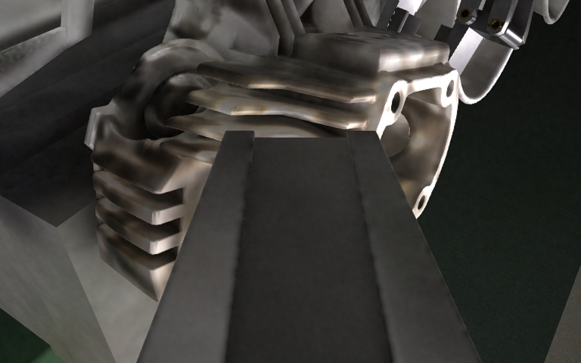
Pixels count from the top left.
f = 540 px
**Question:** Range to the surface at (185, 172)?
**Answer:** approximately 18.1 cm

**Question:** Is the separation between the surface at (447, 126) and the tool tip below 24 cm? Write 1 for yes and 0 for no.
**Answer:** 1

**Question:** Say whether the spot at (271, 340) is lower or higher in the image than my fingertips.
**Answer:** lower

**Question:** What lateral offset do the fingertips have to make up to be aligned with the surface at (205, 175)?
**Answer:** 3.1 cm to the left

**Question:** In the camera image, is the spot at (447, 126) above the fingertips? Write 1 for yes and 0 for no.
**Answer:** 1

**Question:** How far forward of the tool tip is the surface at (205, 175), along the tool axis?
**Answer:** approximately 9.3 cm

